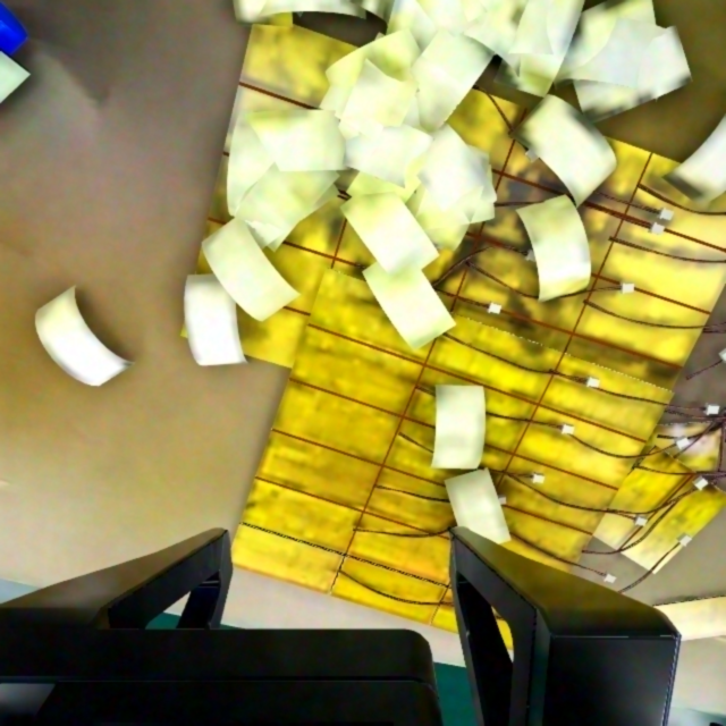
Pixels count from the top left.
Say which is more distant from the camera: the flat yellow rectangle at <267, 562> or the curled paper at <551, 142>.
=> flat yellow rectangle
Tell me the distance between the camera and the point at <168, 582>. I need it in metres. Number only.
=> 0.110
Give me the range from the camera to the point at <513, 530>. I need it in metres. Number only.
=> 0.247
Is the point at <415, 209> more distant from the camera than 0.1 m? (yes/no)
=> Yes
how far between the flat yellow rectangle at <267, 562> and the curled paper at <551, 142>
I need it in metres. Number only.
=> 0.203
